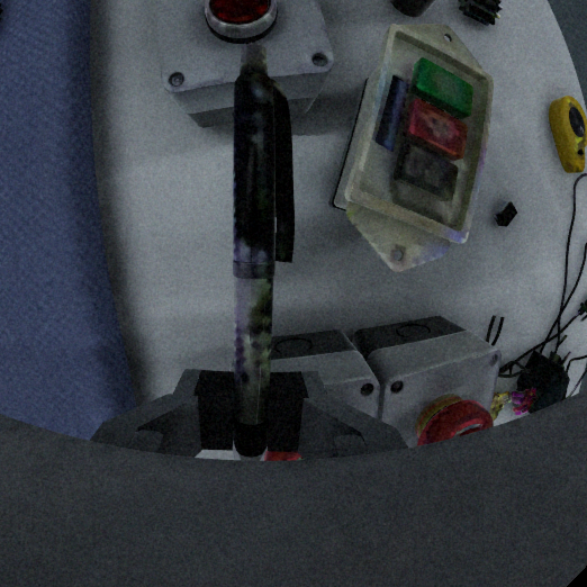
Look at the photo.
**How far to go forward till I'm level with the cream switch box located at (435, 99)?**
24 mm

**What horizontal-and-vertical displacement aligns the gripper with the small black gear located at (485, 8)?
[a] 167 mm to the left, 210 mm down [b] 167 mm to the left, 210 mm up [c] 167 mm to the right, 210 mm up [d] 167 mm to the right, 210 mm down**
[c] 167 mm to the right, 210 mm up

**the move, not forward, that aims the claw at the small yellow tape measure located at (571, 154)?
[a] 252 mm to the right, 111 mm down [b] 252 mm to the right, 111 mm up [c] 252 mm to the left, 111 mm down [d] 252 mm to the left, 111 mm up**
[b] 252 mm to the right, 111 mm up

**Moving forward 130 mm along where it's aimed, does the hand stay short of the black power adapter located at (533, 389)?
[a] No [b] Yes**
[a] No

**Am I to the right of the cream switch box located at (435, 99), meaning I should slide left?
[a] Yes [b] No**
[b] No

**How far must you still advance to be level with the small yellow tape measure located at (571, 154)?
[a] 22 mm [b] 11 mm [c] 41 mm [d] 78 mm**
[d] 78 mm

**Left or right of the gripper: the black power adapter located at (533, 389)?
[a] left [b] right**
[b] right

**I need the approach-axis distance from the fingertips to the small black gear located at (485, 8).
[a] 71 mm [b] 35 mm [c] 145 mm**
[a] 71 mm

